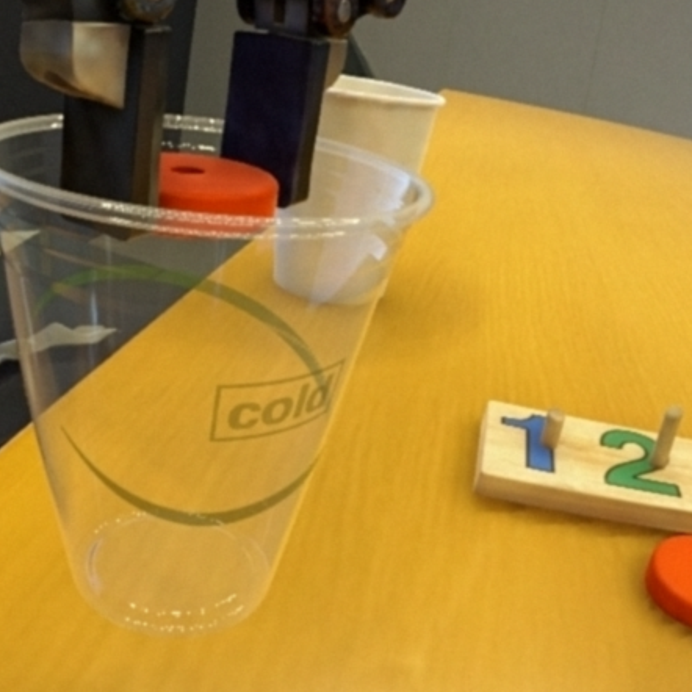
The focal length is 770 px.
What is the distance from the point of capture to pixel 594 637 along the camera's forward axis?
190mm

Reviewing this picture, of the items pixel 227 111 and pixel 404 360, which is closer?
pixel 227 111

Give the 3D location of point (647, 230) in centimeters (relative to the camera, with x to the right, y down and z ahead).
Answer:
(28.5, -10.3, 67.9)

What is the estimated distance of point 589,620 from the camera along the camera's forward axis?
0.197 meters

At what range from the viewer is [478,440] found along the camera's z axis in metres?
0.282

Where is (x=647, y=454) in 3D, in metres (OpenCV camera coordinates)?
(0.109, 0.042, 0.263)

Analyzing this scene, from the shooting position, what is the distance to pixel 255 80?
0.521 ft

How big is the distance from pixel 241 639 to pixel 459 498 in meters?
0.096

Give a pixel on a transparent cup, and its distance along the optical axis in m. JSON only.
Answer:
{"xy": [169, 320], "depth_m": 0.120}

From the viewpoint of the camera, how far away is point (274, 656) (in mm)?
172

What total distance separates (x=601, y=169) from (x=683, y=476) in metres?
0.847

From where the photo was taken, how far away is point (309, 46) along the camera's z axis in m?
0.149

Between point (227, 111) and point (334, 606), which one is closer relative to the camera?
point (227, 111)

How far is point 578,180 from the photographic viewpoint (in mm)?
882

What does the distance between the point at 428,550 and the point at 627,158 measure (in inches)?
44.59

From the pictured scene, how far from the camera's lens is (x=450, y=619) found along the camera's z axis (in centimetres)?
19.3

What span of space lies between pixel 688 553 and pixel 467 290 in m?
0.249
